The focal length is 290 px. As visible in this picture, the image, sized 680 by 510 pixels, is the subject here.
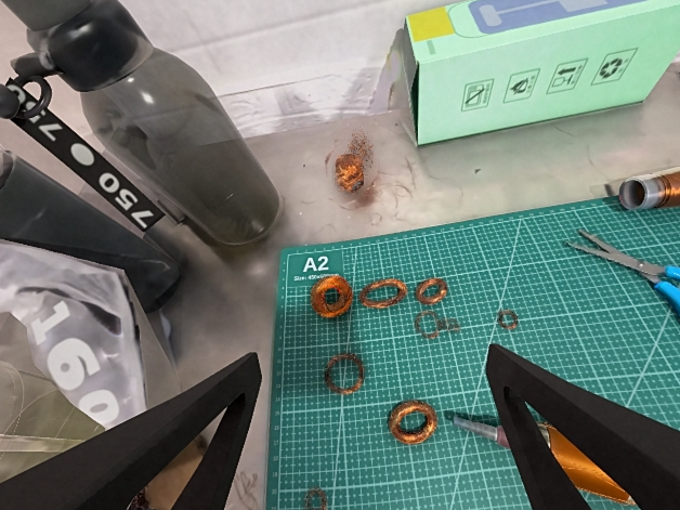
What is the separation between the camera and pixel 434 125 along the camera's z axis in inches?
13.87

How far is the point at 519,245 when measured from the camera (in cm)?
27.7

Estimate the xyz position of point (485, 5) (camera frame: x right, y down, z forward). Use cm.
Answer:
(16.8, -28.3, 31.2)

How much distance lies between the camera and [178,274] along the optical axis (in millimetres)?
364

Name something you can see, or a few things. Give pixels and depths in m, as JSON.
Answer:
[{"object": "blue scissors", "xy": [678, 303], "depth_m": 0.215}, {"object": "mint green cardboard box", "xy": [489, 44], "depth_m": 0.277}, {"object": "tall dark bottle", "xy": [126, 108], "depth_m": 0.220}]

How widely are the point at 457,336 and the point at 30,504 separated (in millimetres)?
258

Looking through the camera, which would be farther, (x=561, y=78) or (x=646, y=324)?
(x=561, y=78)

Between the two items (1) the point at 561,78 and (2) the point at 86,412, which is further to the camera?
(1) the point at 561,78

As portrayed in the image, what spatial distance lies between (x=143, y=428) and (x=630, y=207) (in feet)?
1.288

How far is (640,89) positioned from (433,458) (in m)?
0.461

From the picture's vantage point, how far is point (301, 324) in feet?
0.934

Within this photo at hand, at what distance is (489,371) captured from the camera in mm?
105

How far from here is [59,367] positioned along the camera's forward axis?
0.209 metres

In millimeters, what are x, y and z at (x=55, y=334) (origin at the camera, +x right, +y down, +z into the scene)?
(-188, 53, 208)

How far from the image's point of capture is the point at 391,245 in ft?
1.042

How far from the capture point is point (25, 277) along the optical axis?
0.680ft

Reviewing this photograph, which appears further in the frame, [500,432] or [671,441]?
[500,432]

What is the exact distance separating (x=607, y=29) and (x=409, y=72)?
192 millimetres
